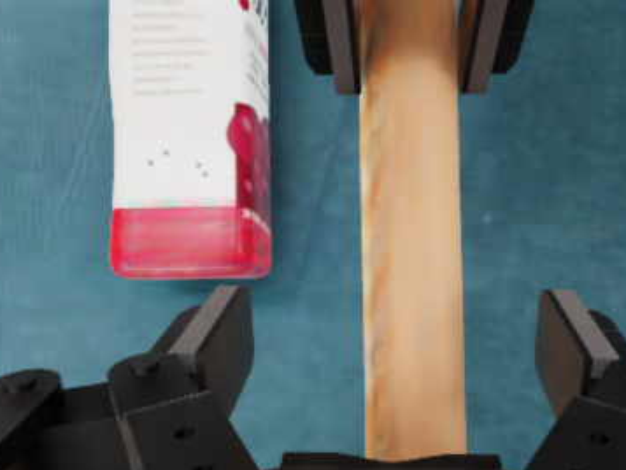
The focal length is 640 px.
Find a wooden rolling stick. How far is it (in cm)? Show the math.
Location: (405, 334)
Edges: (361, 230), (461, 229)
Size in pixels = √((461 - 361)² + (230 - 229)²) = 100 px
Actual size ≈ 2.5 cm
Distance from the camera = focal length · actual size / size in pixels = 640 · 2.5 / 100 = 16.0 cm
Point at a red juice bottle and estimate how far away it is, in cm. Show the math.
Location: (193, 139)
Edges: (113, 139), (267, 139)
Size in pixels = 267 - 113 = 154 px
Actual size ≈ 6.5 cm
Distance from the camera = focal length · actual size / size in pixels = 640 · 6.5 / 154 = 27.0 cm
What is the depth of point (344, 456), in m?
0.091
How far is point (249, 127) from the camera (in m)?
0.263
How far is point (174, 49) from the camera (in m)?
0.259
